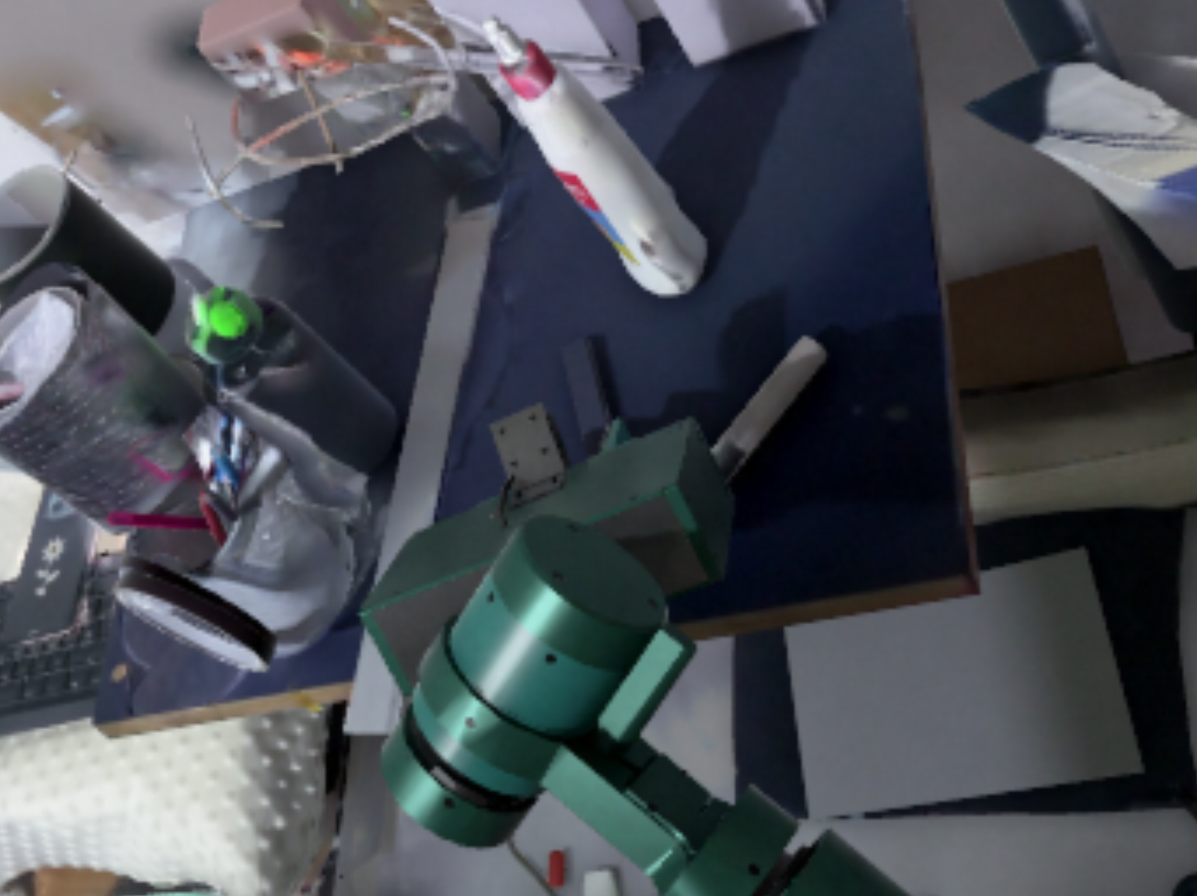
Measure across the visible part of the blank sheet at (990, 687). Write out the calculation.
Real size ≈ 21.1 cm
Edge pixels: (798, 733), (1116, 658)
Apparent size = √((1116 − 798)² + (733 − 658)²) = 327 px
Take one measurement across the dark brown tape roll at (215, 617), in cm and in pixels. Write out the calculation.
Real size ≈ 8.9 cm
Edge pixels: (115, 581), (272, 660)
Apparent size = √((272 − 115)² + (660 − 581)²) = 176 px
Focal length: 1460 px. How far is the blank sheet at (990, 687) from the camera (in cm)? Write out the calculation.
Distance = focal length × real size ÷ apparent size = 1460 × 21.1 ÷ 327 = 94.2 cm
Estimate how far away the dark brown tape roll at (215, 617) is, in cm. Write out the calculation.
Distance = focal length × real size ÷ apparent size = 1460 × 8.9 ÷ 176 = 73.8 cm
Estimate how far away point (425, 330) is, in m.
0.906
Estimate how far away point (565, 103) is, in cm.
73.6
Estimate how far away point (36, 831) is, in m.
1.157
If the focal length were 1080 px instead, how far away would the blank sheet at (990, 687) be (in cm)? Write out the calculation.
Distance = focal length × real size ÷ apparent size = 1080 × 21.1 ÷ 327 = 69.7 cm
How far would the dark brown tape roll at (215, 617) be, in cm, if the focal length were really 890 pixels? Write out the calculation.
Distance = focal length × real size ÷ apparent size = 890 × 8.9 ÷ 176 = 45.0 cm
